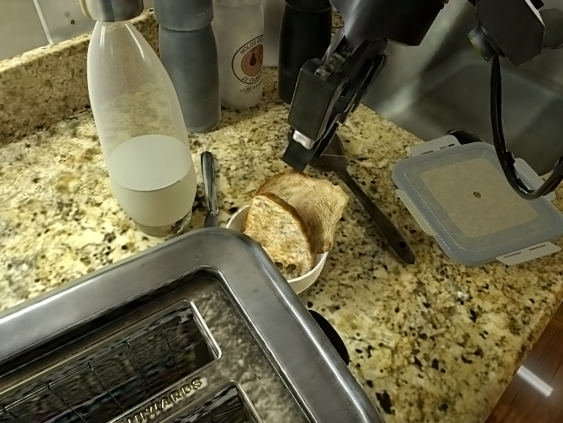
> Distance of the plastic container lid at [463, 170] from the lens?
60.1 cm.
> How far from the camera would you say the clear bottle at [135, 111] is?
37.0 cm.
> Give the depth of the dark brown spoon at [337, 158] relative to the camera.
57.8 cm.
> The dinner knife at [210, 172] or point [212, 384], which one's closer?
Point [212, 384].
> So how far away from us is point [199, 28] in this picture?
51.6 cm.
